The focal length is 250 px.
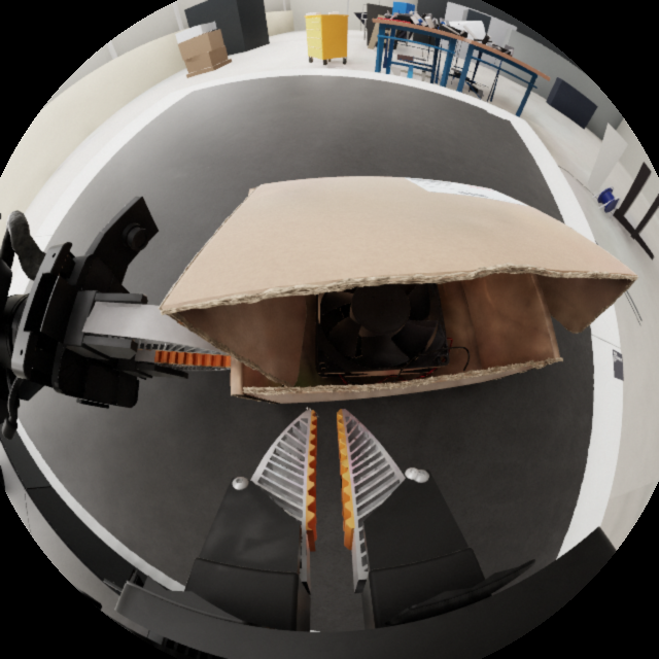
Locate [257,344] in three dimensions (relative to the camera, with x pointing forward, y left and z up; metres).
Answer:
(0.090, 0.026, -0.006)

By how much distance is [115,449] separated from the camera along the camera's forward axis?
160 mm

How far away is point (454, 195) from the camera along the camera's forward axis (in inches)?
3.88

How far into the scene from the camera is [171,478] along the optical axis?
156mm

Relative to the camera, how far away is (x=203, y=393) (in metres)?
0.18

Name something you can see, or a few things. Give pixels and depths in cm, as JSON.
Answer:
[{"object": "black cooling fan", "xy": [386, 305], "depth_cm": 17.1}]

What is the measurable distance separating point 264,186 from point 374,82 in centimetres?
61.6

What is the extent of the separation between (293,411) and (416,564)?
0.15 meters

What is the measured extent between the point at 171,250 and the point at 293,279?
25.8 cm

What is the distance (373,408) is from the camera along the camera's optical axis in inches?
6.92

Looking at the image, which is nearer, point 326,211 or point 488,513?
point 326,211

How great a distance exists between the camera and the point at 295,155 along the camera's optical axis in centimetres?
27.3

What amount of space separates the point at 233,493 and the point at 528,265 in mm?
92

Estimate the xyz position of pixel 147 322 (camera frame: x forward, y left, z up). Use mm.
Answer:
(79, 70, 3)

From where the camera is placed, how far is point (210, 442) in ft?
0.55

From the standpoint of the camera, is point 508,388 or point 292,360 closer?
point 292,360

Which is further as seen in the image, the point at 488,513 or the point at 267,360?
the point at 488,513

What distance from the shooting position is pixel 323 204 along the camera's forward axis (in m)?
0.09
